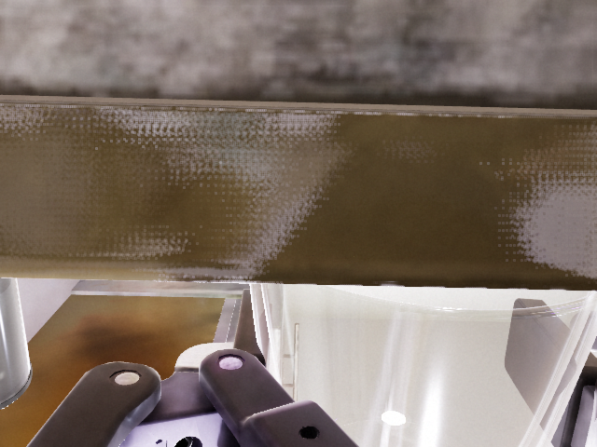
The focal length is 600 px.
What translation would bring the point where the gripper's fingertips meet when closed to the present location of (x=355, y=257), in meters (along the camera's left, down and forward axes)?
(0.018, -0.024, -0.100)

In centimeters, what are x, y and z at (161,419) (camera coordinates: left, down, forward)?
(2.4, 3.5, 10.7)

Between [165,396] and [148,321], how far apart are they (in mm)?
950

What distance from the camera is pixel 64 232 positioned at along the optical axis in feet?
0.222

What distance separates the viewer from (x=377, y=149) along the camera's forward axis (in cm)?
6.5

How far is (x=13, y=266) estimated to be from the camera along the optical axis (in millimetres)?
69

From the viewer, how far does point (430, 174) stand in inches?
2.59

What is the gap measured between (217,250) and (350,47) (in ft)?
0.090

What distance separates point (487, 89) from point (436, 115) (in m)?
0.011

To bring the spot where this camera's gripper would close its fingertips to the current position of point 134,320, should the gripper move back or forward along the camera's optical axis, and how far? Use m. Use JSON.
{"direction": "forward", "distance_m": 0.858}

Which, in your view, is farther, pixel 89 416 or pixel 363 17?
pixel 89 416

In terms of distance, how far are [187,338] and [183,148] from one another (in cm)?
94.1

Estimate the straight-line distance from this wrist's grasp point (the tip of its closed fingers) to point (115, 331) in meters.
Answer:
0.895

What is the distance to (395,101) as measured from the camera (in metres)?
0.071

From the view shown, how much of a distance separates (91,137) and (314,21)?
0.028 m

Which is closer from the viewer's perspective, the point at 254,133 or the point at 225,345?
the point at 254,133

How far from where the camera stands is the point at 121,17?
68mm

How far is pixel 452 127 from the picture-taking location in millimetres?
64

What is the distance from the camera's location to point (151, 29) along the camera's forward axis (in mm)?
68

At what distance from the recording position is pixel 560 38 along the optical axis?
0.068 m

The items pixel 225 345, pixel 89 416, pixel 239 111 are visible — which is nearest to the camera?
pixel 239 111

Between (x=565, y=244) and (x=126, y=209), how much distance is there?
49 mm

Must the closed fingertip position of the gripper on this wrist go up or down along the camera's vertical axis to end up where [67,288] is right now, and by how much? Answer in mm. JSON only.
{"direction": "down", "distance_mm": 91}

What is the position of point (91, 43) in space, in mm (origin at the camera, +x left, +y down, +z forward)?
(24, -21, 69)

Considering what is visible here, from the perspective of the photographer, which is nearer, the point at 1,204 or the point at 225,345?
the point at 1,204

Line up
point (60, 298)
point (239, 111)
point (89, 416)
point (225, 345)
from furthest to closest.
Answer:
point (60, 298) > point (225, 345) > point (89, 416) > point (239, 111)

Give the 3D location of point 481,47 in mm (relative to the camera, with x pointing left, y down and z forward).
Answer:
(-21, -20, 69)
